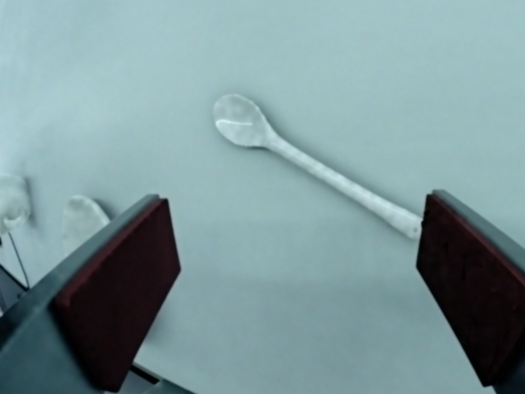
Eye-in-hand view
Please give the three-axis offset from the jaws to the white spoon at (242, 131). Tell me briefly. Shift 0.027 m to the left, 0.013 m up and 0.093 m forward.
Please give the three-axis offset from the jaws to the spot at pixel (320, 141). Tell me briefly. Shift 0.011 m to the right, 0.010 m up and 0.077 m forward.
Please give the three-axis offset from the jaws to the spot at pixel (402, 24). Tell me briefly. Shift 0.046 m to the right, 0.066 m up and 0.066 m forward.
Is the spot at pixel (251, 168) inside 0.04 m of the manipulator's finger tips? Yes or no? no
